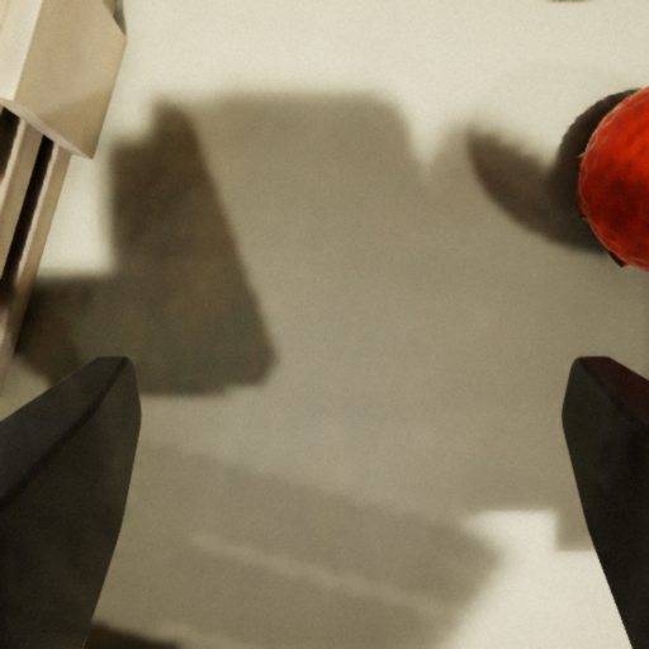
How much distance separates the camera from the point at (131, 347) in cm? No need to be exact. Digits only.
18
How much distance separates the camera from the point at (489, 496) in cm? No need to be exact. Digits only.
18
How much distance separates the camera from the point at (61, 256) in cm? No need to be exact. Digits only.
18
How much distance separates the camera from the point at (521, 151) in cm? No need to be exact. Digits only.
18
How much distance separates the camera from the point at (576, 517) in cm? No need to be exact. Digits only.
18
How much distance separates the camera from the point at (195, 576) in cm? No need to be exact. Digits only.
18
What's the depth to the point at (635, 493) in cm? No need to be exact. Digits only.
7
